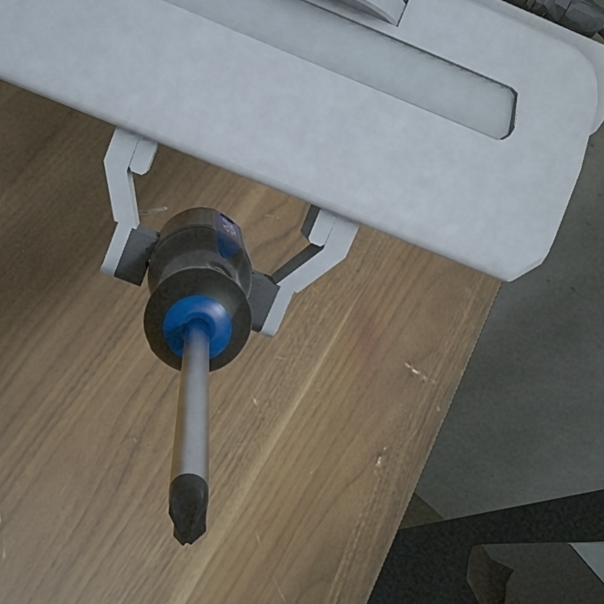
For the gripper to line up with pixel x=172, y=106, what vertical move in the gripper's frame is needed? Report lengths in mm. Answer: Jog 55 mm up.
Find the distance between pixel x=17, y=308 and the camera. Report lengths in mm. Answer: The camera is 497 mm from pixel x=17, y=308.
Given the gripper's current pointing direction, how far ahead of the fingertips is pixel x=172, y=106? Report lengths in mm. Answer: I'd say 172 mm.
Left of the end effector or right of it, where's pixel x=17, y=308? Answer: That's left.
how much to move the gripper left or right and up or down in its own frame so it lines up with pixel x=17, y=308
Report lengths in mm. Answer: Move the gripper 107 mm left and 63 mm down.
